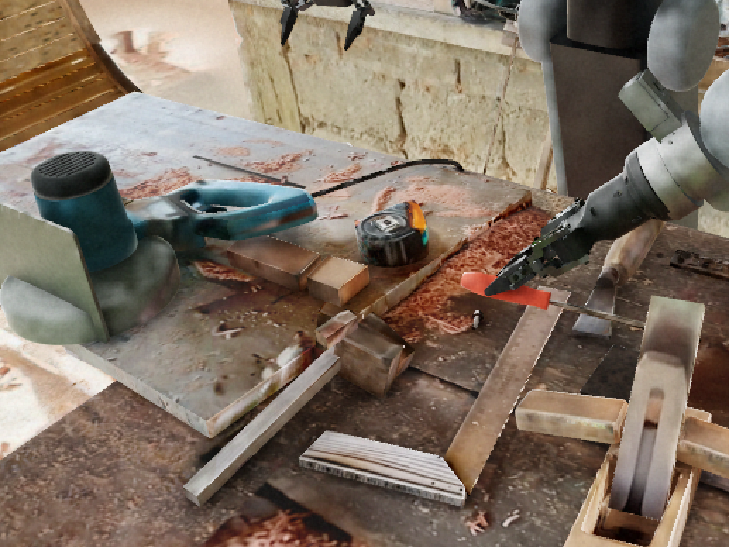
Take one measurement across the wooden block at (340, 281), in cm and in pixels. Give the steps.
True size ~ 6.3 cm
Edge pixels: (309, 274), (365, 288)
Size in the image = sqrt((365 - 309)**2 + (288 - 274)**2) = 58 px
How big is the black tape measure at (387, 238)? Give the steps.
True size ~ 8.4 cm
Edge pixels: (358, 249), (426, 226)
Size in the image = sqrt((426 - 358)**2 + (249 - 226)**2) = 72 px
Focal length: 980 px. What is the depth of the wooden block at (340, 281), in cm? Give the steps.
Distance from the camera = focal length * true size / size in the image = 980 * 6.3 / 58 = 106.4 cm
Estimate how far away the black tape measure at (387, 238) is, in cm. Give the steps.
Distance from the camera = focal length * true size / size in the image = 980 * 8.4 / 72 = 114.3 cm
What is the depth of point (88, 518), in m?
0.838
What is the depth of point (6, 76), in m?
2.464
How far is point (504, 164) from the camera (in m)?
2.760
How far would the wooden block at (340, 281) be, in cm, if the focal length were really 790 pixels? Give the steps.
Distance from the camera = focal length * true size / size in the image = 790 * 6.3 / 58 = 85.8 cm
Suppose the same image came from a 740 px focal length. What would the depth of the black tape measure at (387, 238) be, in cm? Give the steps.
Distance from the camera = focal length * true size / size in the image = 740 * 8.4 / 72 = 86.3 cm
